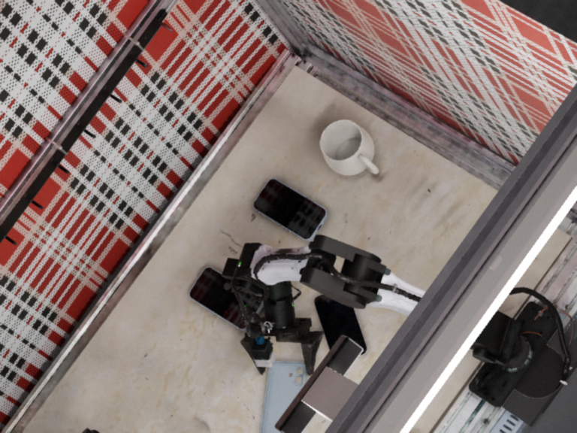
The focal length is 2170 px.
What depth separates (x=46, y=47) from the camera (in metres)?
3.785

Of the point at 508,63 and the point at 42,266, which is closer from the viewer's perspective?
the point at 508,63

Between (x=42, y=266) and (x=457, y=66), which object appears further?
(x=42, y=266)

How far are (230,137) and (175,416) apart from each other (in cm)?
58.4

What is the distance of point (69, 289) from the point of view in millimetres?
4286

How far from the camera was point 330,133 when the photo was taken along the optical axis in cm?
420.4

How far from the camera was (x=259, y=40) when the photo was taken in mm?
4317

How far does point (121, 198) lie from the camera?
13.998ft

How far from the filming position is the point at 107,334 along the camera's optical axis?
13.998 ft

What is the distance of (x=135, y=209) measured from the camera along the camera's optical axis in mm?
4331

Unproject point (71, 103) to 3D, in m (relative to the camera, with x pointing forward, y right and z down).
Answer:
(3.938, -0.393, -0.205)

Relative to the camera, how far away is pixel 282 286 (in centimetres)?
401.0

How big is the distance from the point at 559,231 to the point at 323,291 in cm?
51.7

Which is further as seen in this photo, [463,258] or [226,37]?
[226,37]

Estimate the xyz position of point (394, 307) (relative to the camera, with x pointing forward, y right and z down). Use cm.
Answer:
(380.6, 18.5, 15.9)

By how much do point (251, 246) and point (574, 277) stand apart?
59.7 cm

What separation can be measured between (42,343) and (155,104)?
537 mm
